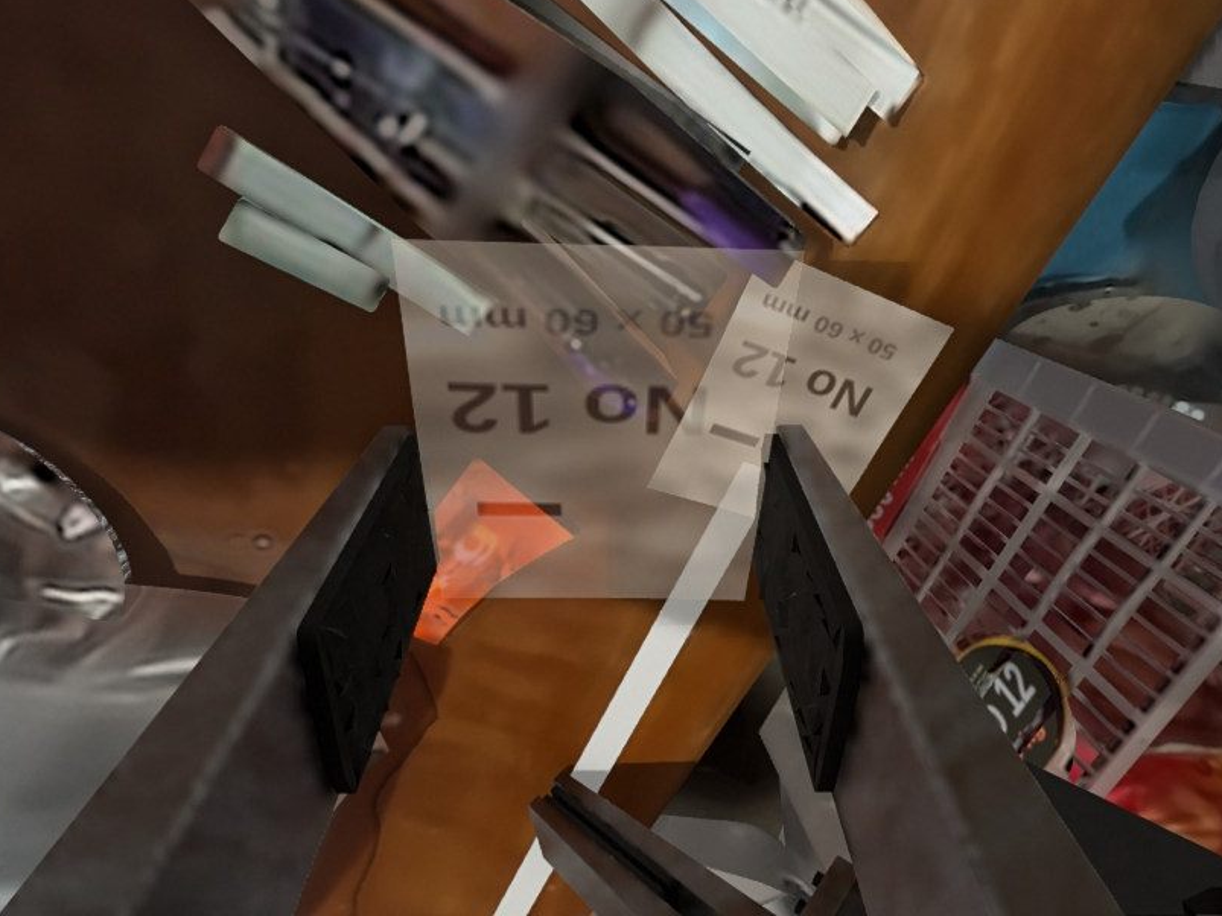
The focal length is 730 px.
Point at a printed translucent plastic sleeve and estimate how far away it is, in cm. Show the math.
Position in the image: (591, 452)
Edge pixels: (415, 417), (772, 427)
Apparent size = sqrt((772 - 415)^2 + (427 - 417)^2) = 357 px
Real size ≈ 5.0 cm
Distance from the camera = focal length * real size / apparent size = 730 * 5.0 / 357 = 10.2 cm
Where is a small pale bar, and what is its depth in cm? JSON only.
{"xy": [256, 184], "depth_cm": 12.8}
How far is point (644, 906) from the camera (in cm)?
17.6
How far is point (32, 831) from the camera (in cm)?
13.6
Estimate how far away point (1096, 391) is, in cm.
45.1
